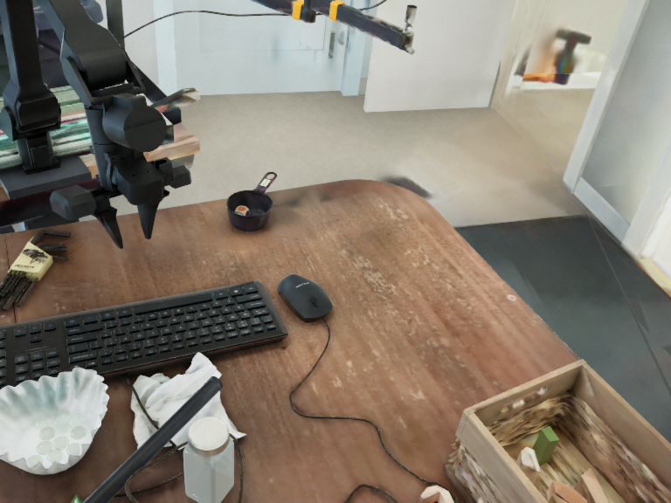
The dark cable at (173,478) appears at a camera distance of 76.3 cm.
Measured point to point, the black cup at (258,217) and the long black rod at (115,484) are 54.1 cm apart.
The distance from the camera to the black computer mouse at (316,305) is 100.2 cm.
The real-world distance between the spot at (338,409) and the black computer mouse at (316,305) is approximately 18.1 cm.
